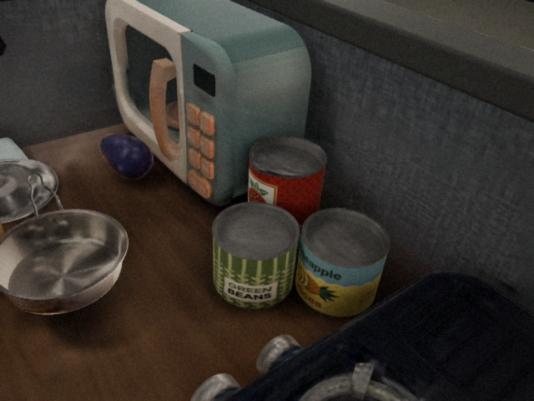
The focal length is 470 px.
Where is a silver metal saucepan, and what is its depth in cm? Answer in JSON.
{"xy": [65, 252], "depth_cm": 38.0}
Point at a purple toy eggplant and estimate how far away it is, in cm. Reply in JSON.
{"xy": [118, 149], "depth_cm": 44.2}
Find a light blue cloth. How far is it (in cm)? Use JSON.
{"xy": [16, 153], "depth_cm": 47.6}
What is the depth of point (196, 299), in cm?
35.1
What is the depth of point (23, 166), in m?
0.46
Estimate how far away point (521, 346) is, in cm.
28.3
